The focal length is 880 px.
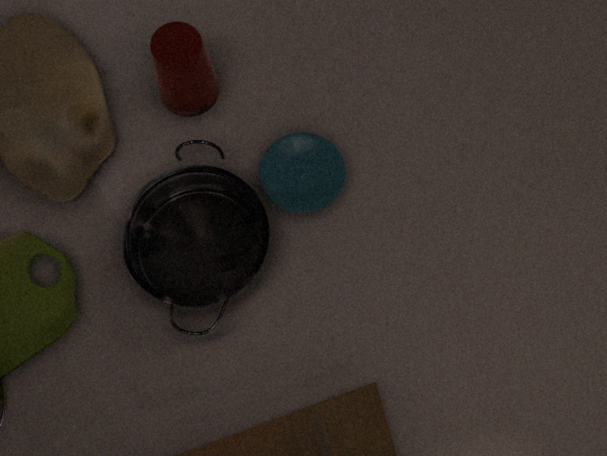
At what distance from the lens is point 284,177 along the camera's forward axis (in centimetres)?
62.1

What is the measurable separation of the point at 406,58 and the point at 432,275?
0.542ft

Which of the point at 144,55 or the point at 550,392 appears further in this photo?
the point at 144,55

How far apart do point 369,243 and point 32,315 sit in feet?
0.758

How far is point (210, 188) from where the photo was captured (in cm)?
61.5

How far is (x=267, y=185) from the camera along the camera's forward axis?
61.4 centimetres

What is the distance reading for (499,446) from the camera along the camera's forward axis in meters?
0.565

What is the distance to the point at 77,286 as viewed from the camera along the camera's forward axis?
1.958ft

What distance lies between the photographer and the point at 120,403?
1.880ft

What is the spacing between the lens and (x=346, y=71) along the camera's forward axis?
64.7 cm

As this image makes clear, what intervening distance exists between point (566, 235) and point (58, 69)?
0.378m

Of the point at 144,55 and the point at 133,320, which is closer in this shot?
the point at 133,320

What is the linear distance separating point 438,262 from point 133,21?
0.944 feet

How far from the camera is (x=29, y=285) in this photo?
1.937 feet

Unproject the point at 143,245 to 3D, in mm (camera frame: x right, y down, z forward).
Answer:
(-110, 12, 605)

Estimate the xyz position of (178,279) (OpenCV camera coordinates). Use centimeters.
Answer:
(-8.5, 3.5, 59.8)

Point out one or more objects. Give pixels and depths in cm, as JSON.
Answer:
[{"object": "cream oval toy", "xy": [34, 52], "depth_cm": 63.7}, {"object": "blue saucer", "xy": [287, 165], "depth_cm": 62.4}, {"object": "red tapered container", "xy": [191, 93], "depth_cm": 60.7}, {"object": "silver metal pot", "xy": [223, 222], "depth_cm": 61.0}]
